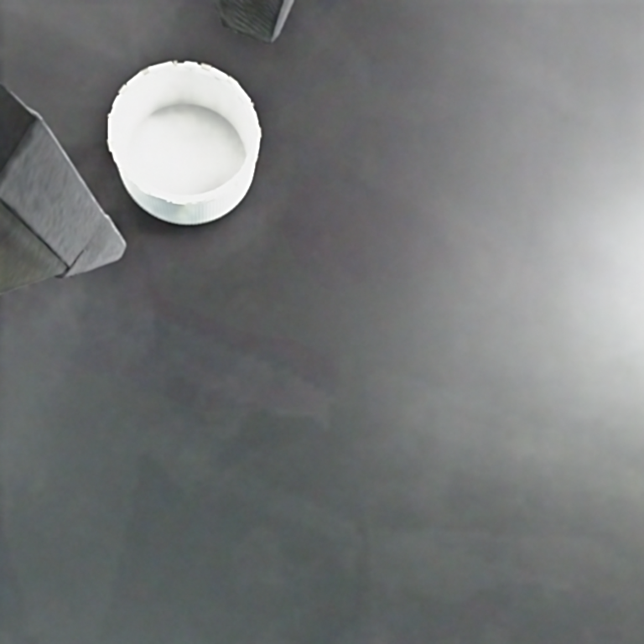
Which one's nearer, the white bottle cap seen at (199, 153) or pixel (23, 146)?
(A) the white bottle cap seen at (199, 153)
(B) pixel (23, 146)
B
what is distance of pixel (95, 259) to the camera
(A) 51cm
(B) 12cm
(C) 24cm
B
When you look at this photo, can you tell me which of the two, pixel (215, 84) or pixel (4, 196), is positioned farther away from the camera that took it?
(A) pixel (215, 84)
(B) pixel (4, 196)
A
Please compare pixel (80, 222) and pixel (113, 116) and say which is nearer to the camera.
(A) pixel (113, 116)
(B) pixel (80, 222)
B
